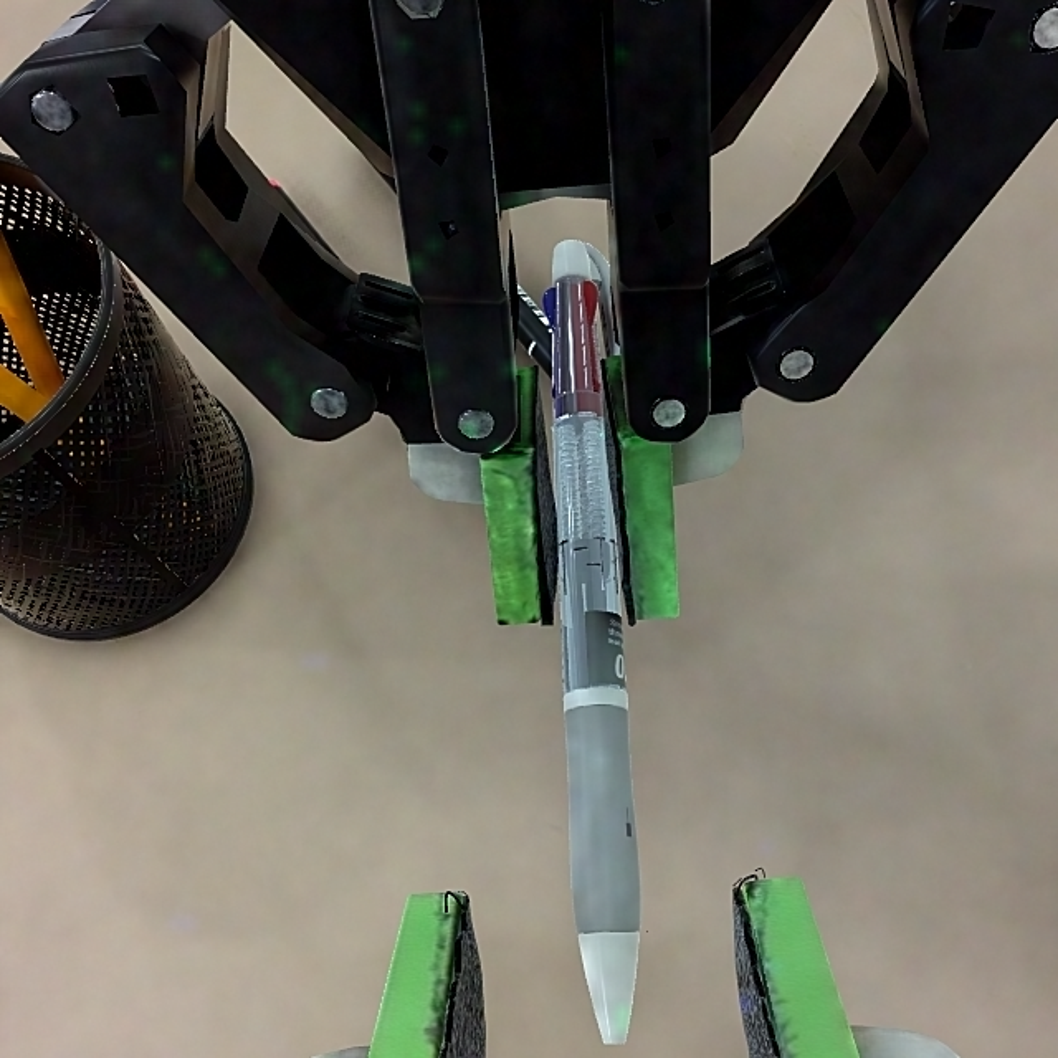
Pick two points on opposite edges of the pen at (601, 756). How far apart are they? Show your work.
Physical span ≈ 14.1 cm
Edge pixels: (576, 240), (615, 1044)
Span in the image = √((615 - 576)² + (1044 - 240)²) = 805 px
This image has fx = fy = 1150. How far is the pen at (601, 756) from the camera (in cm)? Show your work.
Distance from the camera = focal length · physical span / span in the image = 1150 · 14.1 / 805 = 20.1 cm
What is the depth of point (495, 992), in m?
0.27
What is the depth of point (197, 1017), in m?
0.27
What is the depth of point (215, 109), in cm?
15.5
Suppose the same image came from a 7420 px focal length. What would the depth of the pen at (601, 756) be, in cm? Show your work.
Distance from the camera = focal length · physical span / span in the image = 7420 · 14.1 / 805 = 130.0 cm
